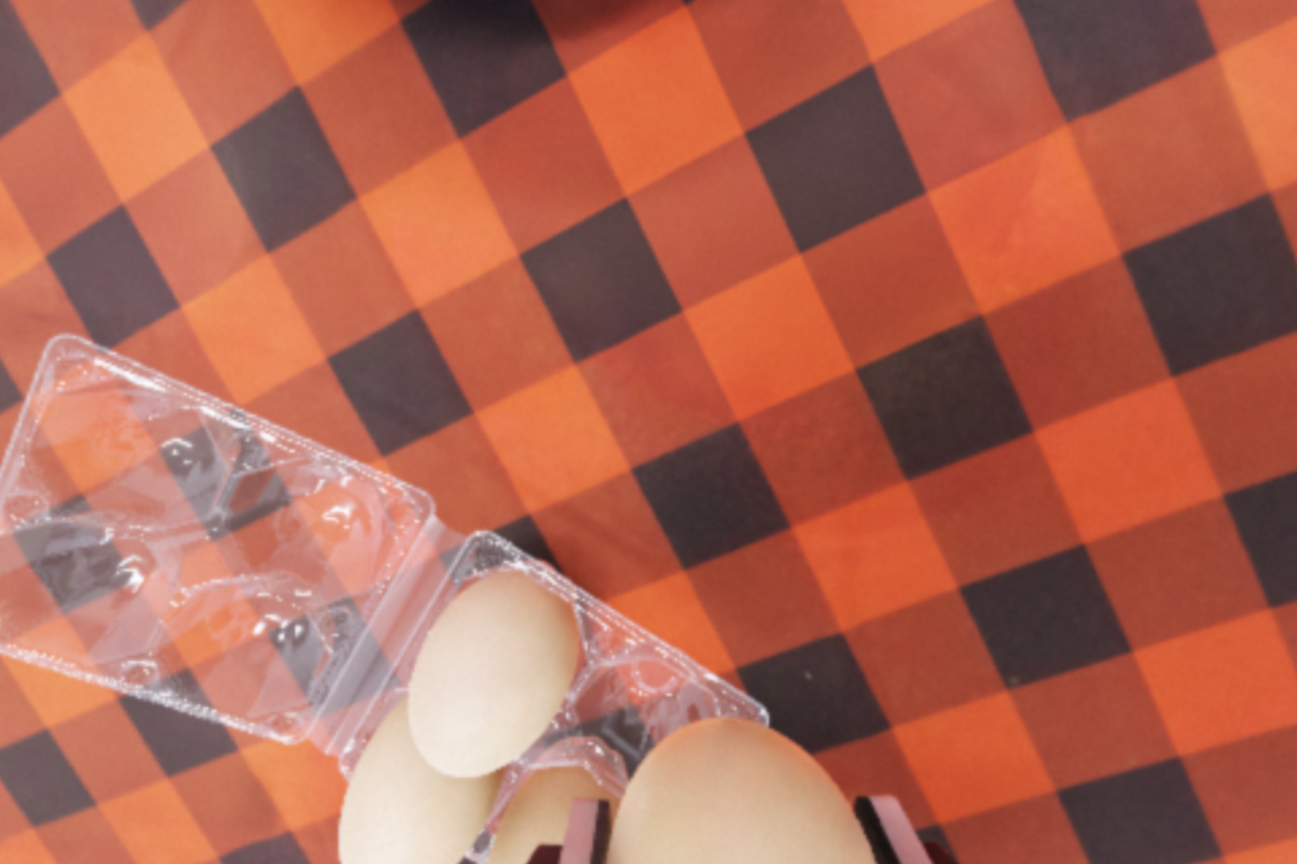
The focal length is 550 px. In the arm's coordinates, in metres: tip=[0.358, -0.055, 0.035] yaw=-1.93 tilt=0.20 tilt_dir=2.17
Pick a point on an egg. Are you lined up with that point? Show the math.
Egg: at (502, 621)
Spot straight below the gripper: (730, 744)
Offset right in the image ≈ -0.062 m
Offset up in the image ≈ 0.010 m
Image right, in the arm's axes = (cos(yaw), sin(yaw)) = (cos(-1.93), sin(-1.93)) = (-0.352, -0.936)
Image up, in the arm's axes = (-sin(yaw), cos(yaw)) = (0.936, -0.352)
Move = offset right × image right + offset up × image up = -0.062 × (-0.352, -0.936) + 0.010 × (0.936, -0.352) = (0.031, 0.055) m
Goal = tip + move = (0.358, -0.055) + (0.031, 0.055) = (0.389, 0.000) m
Distance to move = √(0.031² + 0.055²) = 0.063 m
Lined up (within 0.02 m)? 0.063 ≥ 0.02, so no
